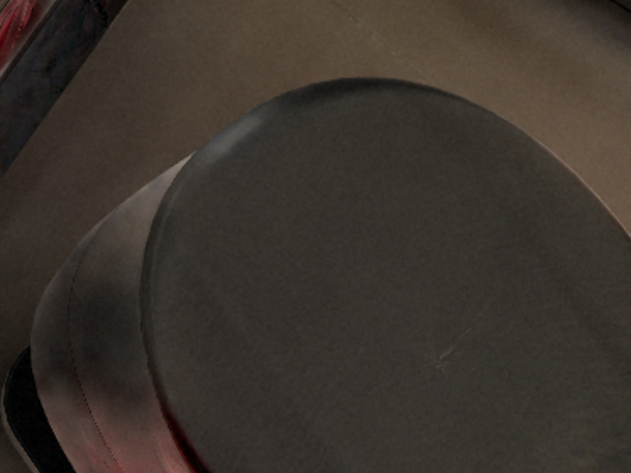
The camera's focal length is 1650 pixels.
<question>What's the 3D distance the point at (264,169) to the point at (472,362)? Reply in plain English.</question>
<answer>Straight-line distance, the point at (264,169) to the point at (472,362): 47 millimetres.</answer>
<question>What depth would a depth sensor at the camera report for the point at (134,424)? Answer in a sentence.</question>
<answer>From the lens, the point at (134,424) is about 287 millimetres away.</answer>
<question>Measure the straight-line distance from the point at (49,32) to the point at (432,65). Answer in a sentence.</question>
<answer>The actual distance between the point at (49,32) and the point at (432,65) is close to 236 millimetres.</answer>
